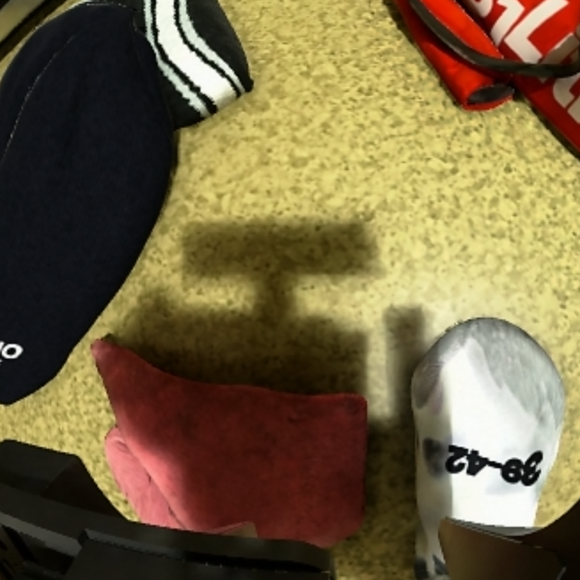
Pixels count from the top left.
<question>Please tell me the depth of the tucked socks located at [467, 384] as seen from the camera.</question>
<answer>Roughly 0.168m from the viewpoint.</answer>
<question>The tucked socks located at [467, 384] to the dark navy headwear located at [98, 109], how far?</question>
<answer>Around 0.233m, point to point.</answer>
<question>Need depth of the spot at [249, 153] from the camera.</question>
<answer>Close to 0.221m.</answer>
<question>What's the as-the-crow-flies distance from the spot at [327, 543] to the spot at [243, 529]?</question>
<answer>It's about 0.089m.</answer>
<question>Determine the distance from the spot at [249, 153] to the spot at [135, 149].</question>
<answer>Estimated: 0.066m.</answer>
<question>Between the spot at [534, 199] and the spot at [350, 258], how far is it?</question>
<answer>~0.110m</answer>
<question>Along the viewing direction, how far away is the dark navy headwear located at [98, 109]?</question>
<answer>Its depth is about 0.181m.</answer>
